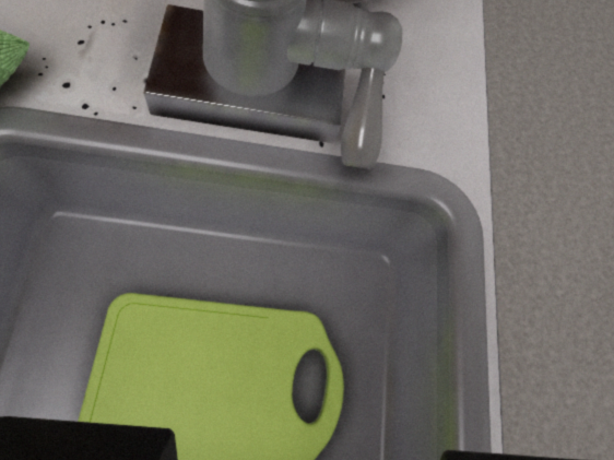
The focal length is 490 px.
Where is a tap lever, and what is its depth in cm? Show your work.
Pixel: (356, 139)
Opposite edges: (357, 166), (373, 68)
Span in pixels = √((373 − 357)² + (166 − 68)²) = 99 px
Real span ≈ 3.9 cm
Distance from the camera = focal length × real span / span in pixels = 490 × 3.9 / 99 = 19.3 cm
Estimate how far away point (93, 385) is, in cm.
22.2
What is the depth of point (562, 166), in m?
0.853
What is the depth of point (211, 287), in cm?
25.5
